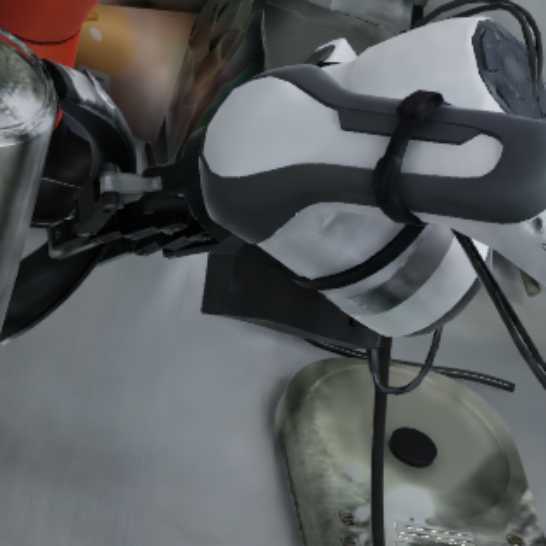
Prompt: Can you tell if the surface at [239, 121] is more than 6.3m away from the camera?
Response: no

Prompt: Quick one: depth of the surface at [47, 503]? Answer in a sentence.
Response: That's 3.04m.

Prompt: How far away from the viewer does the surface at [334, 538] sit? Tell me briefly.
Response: 3.07m or so.

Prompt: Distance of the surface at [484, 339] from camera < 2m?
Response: no

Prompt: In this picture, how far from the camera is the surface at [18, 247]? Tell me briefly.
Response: Depth: 2.81m.

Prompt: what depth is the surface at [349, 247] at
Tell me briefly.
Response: Roughly 2.64m.

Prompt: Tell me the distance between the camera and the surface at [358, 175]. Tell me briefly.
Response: Looks like 2.57m.

